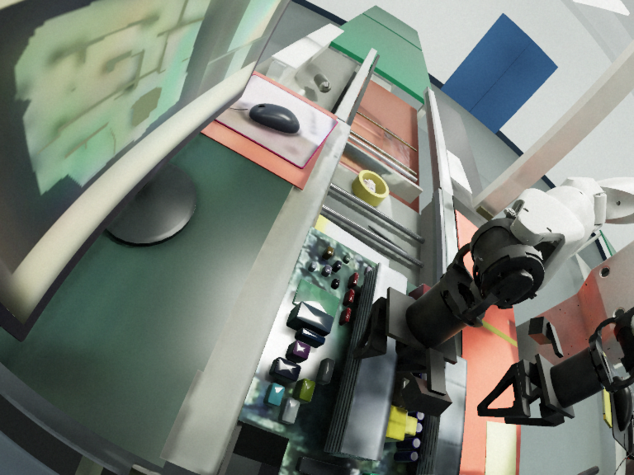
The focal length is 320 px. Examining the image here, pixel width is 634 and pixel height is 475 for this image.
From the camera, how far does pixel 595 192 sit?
0.417m

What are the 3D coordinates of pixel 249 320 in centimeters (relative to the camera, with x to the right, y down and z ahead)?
(-8.8, 10.8, 39.8)

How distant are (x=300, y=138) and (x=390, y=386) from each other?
0.516 meters

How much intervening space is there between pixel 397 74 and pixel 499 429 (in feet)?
6.367

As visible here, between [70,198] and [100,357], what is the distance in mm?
192

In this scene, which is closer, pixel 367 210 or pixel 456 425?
pixel 456 425

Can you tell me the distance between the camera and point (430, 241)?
32.16 inches

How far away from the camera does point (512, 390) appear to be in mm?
559

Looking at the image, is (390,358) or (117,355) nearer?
(117,355)

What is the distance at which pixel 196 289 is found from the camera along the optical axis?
1.263 ft

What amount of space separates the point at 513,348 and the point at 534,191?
1.723 feet

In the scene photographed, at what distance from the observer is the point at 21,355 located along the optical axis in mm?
228

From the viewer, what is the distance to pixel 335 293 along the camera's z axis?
1.597 feet

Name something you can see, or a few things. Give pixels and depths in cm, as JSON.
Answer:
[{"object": "computer mouse", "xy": [265, 112], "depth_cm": 61.4}]

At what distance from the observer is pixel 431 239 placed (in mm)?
817

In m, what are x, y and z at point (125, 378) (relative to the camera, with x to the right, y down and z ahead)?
(-0.213, 0.157, 0.283)

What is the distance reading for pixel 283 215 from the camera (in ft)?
1.731

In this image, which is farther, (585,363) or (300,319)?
(300,319)
